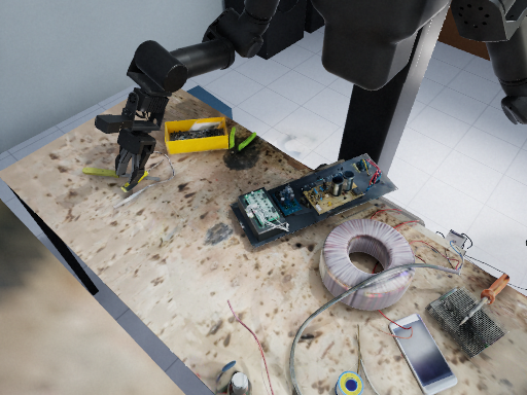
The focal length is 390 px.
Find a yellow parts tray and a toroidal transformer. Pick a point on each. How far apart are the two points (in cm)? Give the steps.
Yellow parts tray: at (171, 147), depth ~ 115.1 cm
Toroidal transformer: at (341, 270), depth ~ 85.6 cm
Gap in the image plane ~ 53.4 cm
Depth gap = 115.1 - 85.6 = 29.5 cm
Distance = sqrt(gap in the image plane**2 + depth gap**2) = sqrt(53.4**2 + 29.5**2) = 61.0 cm
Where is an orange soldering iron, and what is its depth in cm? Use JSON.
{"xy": [493, 289], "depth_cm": 87.3}
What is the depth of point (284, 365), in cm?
80.3
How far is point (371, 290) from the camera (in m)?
0.82
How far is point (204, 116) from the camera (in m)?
1.28
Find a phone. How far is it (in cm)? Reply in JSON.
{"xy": [433, 370], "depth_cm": 78.9}
